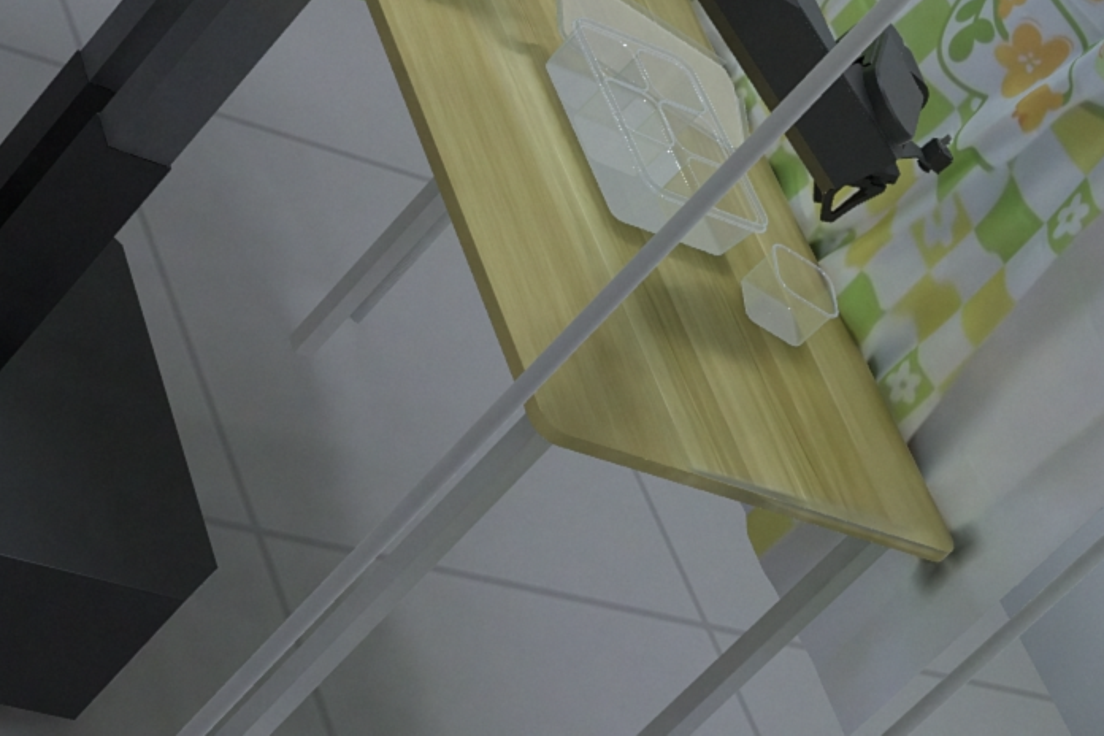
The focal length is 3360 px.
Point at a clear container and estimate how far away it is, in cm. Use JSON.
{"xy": [790, 281], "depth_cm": 369.4}
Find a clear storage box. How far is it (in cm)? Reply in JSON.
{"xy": [592, 105], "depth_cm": 366.3}
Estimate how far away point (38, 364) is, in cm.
362.1
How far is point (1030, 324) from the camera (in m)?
3.581
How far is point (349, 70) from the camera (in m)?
5.109
